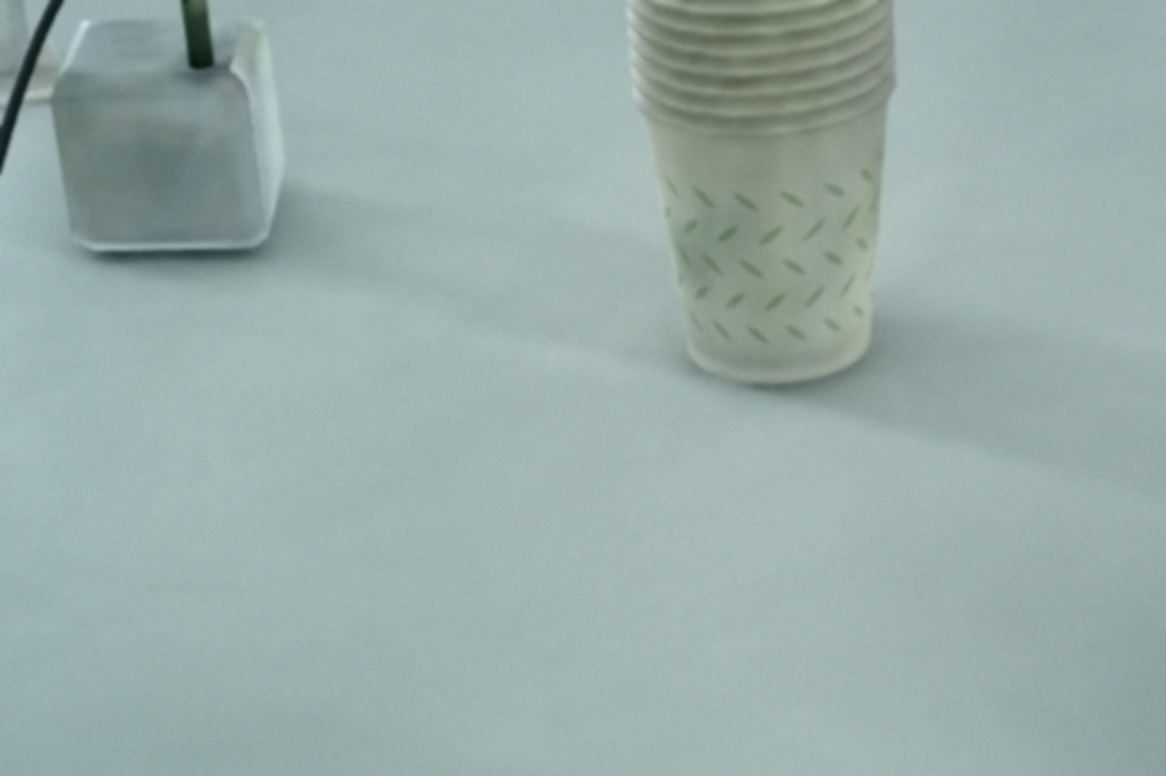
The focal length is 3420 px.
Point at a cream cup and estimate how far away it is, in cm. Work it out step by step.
Pixel: (728, 77)
Endpoints: (658, 192), (881, 192)
Size in the image = 881 − 658 = 223 px
True size ≈ 6.4 cm
Distance from the camera = focal length × true size ÷ size in the image = 3420 × 6.4 ÷ 223 = 98.2 cm
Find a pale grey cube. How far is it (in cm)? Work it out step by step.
Pixel: (165, 109)
Endpoints: (153, 19), (182, 248)
Size in the image = √((182 − 153)² + (248 − 19)²) = 231 px
True size ≈ 7.8 cm
Distance from the camera = focal length × true size ÷ size in the image = 3420 × 7.8 ÷ 231 = 115.5 cm
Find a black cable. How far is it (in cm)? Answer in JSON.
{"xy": [6, 138], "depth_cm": 93.5}
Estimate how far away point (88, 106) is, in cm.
108.3
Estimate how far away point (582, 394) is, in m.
1.000
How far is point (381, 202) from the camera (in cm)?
113.4
